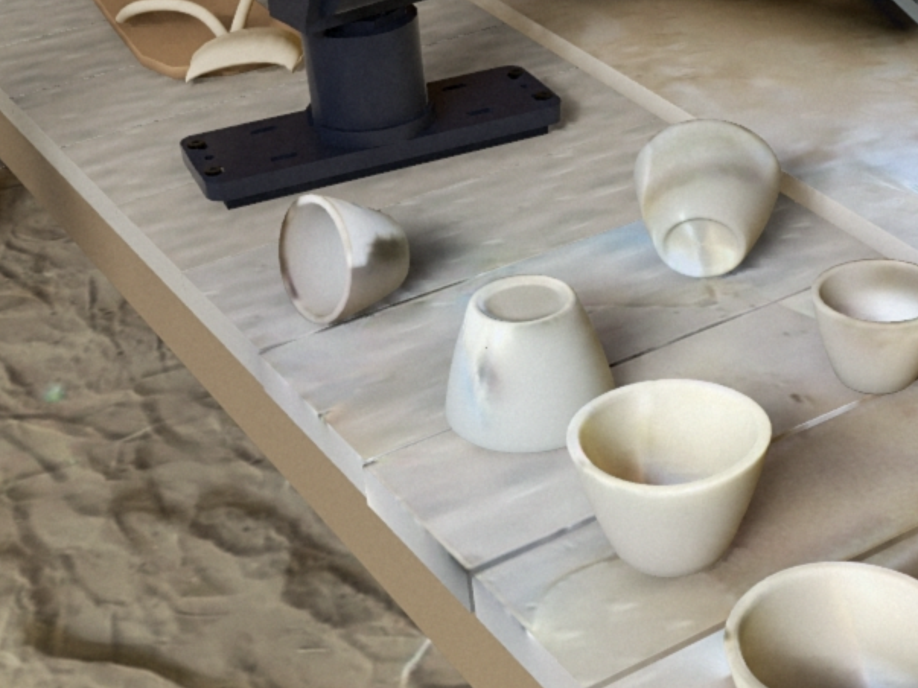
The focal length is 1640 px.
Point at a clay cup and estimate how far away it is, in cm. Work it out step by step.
Pixel: (347, 264)
Edges: (278, 259), (409, 259)
Apparent size = 409 - 278 = 131 px
Actual size: about 6.1 cm
Depth = focal length * actual size / apparent size = 1640 * 6.1 / 131 = 76.4 cm
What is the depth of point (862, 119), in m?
0.852
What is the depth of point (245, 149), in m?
0.862
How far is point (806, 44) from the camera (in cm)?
94.3
